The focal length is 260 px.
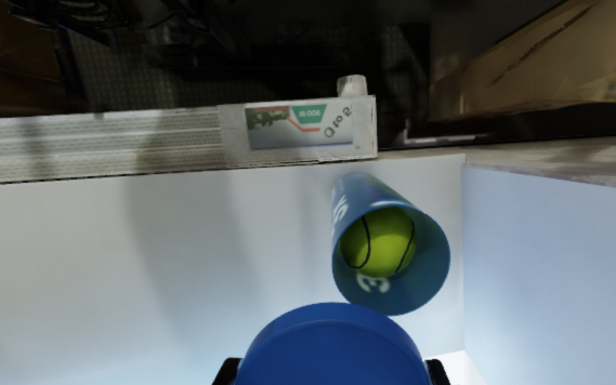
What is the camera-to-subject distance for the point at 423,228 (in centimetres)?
19.0

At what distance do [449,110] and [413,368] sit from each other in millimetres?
935

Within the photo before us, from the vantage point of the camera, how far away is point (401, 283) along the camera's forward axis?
187 mm

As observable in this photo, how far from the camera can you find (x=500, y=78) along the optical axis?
550mm

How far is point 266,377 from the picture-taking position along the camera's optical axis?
100 mm

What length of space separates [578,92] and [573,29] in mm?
101

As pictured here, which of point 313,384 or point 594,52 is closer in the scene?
point 313,384

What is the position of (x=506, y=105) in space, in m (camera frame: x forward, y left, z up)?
(0.540, -0.466, 0.202)

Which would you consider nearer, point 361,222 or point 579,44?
point 361,222

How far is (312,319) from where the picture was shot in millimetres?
93

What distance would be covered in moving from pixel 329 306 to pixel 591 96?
1.942ft

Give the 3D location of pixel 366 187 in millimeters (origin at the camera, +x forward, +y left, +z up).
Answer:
(212, -53, 4)

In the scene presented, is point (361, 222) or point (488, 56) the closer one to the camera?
point (361, 222)

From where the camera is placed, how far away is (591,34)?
0.335m

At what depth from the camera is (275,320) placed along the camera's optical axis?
4.07 inches

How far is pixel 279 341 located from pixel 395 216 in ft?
0.393

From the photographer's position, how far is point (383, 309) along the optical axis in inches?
6.50
